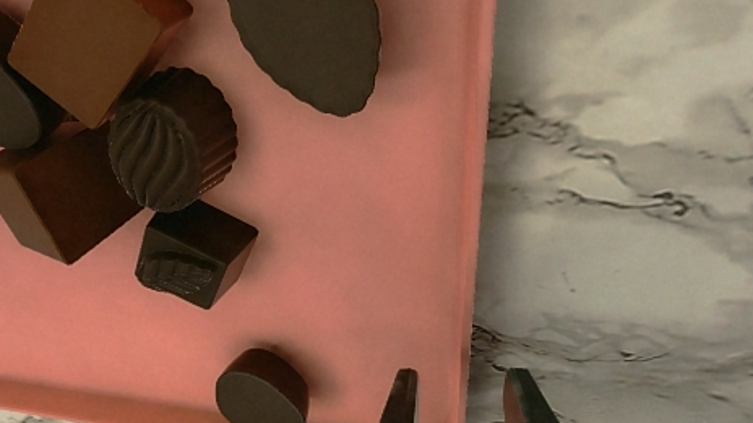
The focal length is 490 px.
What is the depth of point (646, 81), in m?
0.104
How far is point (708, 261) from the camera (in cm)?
12.8
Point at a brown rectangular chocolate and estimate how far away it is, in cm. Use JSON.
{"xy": [98, 31], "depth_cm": 10.0}
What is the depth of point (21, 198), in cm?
11.1
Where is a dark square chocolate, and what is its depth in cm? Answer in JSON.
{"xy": [185, 258], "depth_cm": 13.0}
